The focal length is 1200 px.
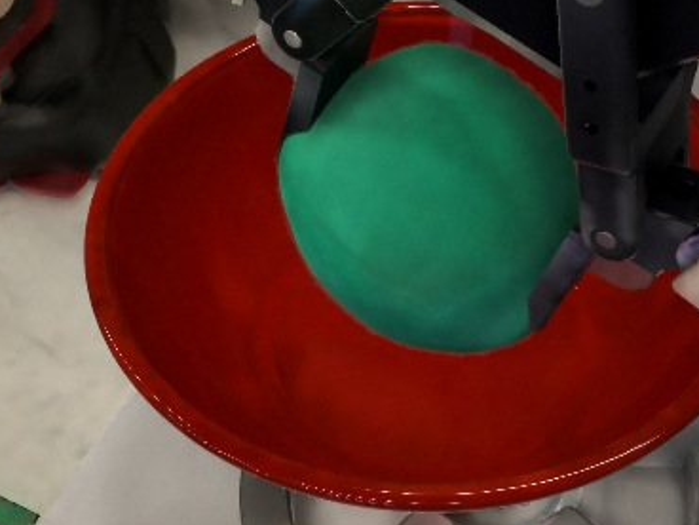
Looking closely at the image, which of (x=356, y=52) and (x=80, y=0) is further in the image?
(x=80, y=0)

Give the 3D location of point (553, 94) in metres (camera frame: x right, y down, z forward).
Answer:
(0.057, -0.047, 0.331)

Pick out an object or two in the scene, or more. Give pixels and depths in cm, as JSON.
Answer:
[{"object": "green ball", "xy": [418, 151], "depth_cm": 24.8}]

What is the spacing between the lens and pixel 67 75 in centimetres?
103.7

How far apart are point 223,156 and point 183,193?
1.8 cm

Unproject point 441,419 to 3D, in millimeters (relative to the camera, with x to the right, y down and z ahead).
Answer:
(23, 39, 302)

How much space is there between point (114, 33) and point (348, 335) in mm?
781

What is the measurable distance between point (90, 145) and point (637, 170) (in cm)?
87.2

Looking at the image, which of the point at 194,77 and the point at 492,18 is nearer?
the point at 492,18

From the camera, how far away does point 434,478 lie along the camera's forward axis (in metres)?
0.290

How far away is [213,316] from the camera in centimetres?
31.2

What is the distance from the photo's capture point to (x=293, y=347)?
0.319 m

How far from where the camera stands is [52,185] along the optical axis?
1.034 meters

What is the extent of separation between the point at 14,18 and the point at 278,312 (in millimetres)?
809

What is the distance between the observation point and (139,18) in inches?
41.55

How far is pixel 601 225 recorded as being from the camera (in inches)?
8.79

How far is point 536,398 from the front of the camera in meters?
0.305

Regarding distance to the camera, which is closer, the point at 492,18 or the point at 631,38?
the point at 631,38
